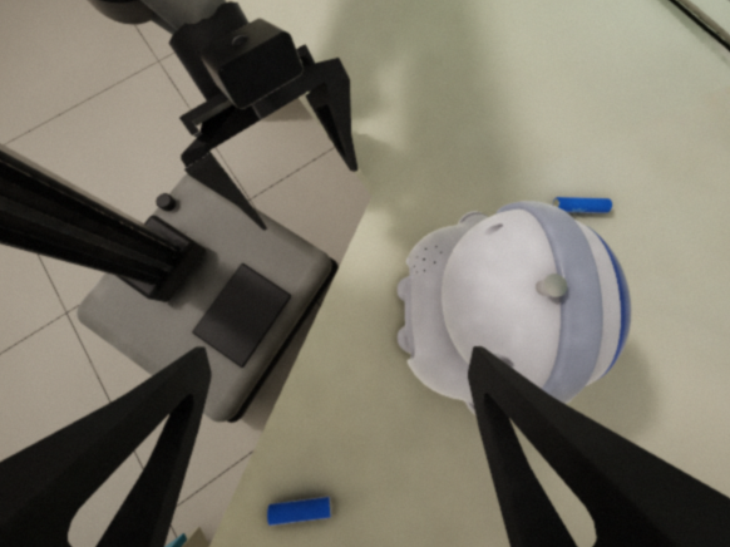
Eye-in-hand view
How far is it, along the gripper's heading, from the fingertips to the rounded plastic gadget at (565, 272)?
40 mm

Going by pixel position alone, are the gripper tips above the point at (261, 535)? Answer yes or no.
yes

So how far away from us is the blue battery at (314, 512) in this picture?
286 mm

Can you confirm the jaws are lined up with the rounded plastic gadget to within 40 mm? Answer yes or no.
no

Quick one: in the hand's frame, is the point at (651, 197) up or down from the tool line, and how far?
down 33 mm

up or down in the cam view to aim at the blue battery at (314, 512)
down

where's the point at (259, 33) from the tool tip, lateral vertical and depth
left 43 mm; up 101 mm; forward 126 mm

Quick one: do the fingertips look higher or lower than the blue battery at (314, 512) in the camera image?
higher

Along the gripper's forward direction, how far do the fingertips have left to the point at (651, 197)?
248 mm

